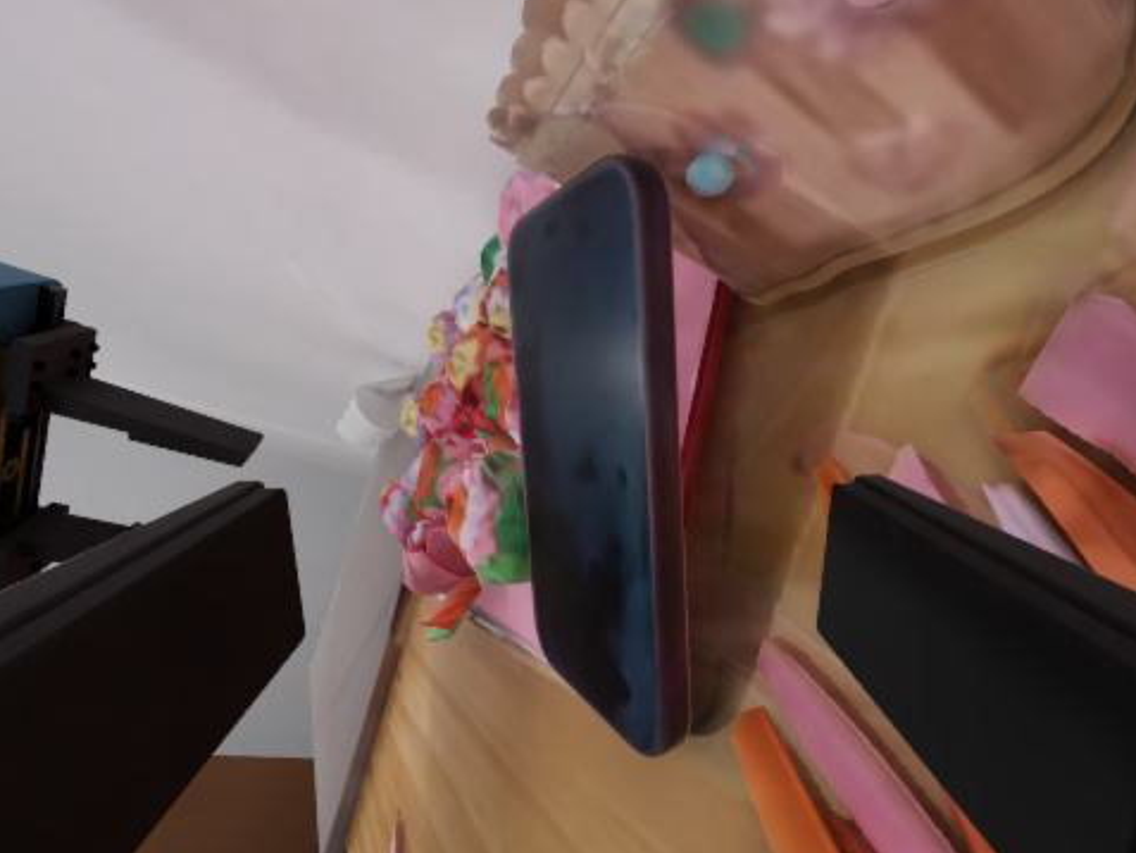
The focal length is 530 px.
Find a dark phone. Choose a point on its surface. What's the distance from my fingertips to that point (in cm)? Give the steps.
Where the fingertips would meet: at (561, 567), depth ≈ 7.3 cm
Dark phone: at (563, 346), depth ≈ 14.9 cm
Ahead = object depth − fingertip depth = 14.9 − 7.3 = 7.6 cm
Right of the fingertips ≈ -0.1 cm
Down from the fingertips ≈ -4.3 cm
Distance = √(ahead² + right² + down²) = √(7.6² + (-0.1)² + (-4.3)²) = 8.7 cm
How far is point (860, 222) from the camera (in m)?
0.127
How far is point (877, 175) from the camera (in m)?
0.112
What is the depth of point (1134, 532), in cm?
7.9
